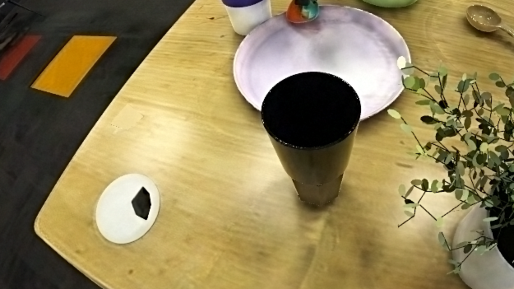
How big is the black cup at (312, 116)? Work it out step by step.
True size ~ 10.0 cm
Edge pixels: (293, 74), (342, 179)
Apparent size = sqrt((342 - 293)**2 + (179 - 74)**2) = 116 px
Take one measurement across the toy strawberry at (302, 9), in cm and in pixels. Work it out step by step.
True size ~ 5.0 cm
Edge pixels: (287, 11), (319, 7)
Apparent size = sqrt((319 - 287)**2 + (11 - 7)**2) = 32 px
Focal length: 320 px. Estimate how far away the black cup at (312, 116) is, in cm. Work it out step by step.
Depth = focal length * true size / apparent size = 320 * 10.0 / 116 = 27.6 cm
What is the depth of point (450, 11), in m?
0.465
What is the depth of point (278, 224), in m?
0.307
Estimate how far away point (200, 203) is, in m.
0.337
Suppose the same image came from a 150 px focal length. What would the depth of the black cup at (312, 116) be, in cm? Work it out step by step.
Depth = focal length * true size / apparent size = 150 * 10.0 / 116 = 12.9 cm
